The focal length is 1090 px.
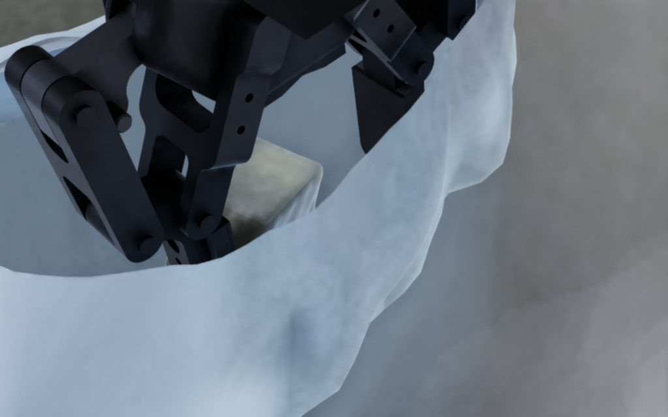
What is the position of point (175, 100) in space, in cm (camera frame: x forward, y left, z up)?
(29.2, 4.2, 2.9)

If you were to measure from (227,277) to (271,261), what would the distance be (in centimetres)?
1.2

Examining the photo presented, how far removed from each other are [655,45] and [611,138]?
0.189ft

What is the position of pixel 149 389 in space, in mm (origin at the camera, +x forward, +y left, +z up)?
(275, 47, -46)

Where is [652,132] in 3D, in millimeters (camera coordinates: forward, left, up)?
(431, -126, 30)

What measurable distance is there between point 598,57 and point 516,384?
0.524ft

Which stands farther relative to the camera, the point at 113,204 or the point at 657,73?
the point at 657,73

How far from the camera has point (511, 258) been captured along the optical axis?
1.290 ft

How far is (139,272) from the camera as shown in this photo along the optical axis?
27.1cm

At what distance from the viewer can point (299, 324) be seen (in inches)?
11.32

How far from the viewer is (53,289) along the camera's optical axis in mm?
270

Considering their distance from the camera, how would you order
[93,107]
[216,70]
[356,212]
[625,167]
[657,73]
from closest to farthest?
[93,107] < [216,70] < [356,212] < [625,167] < [657,73]

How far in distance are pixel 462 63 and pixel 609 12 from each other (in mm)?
189

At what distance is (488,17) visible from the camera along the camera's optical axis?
0.309 m

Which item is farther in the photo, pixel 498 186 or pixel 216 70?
pixel 498 186

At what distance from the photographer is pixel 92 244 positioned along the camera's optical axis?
39.0 cm

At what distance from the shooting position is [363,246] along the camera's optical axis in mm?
289

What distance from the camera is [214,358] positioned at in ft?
0.905

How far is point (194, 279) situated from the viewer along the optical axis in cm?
27.3

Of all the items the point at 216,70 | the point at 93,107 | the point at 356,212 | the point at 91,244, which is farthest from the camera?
the point at 91,244

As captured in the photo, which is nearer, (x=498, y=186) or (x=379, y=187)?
(x=379, y=187)

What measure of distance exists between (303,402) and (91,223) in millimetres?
77

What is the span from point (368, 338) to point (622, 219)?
0.109 m
